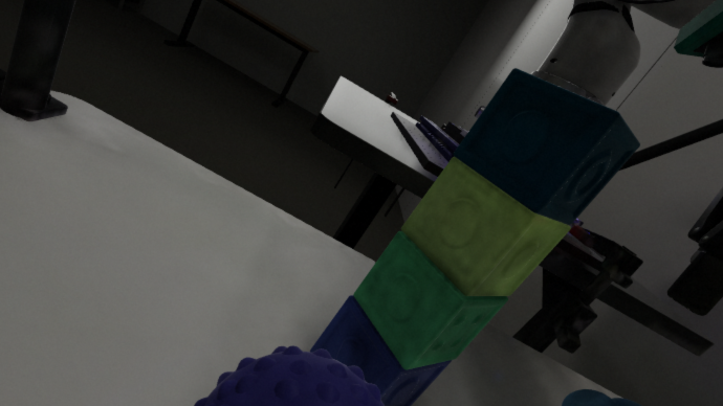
Question: Distance of the dark blue cube at [551, 167] from the lens (cm)?
Answer: Estimated at 18.1 centimetres.

Question: Okay, how far behind the light green cube at [485, 257] does the spot at [490, 362] sit (cm)?
Answer: About 19.7 centimetres further away.

Question: How much is the distance from the light green cube at [485, 257] to the dark blue cube at [551, 167] (cm)?
Answer: Straight line: 5.2 centimetres.

Question: I want to know how far the spot at [73, 356] is from the camera. I need it in cm.
Answer: The camera is 17.0 centimetres from the spot at [73, 356].

Question: How far does the spot at [637, 305] lie from the point of view of this shot (cm)?
Answer: Maybe 52.2 centimetres.

Question: I'm checking: the spot at [67, 264] further than 9.9 centimetres from the camera? Reply YES or NO.
Answer: YES.

Question: Which has the larger depth value, the spot at [176, 196] or the spot at [701, 113]?
Answer: The spot at [701, 113], I'd say.

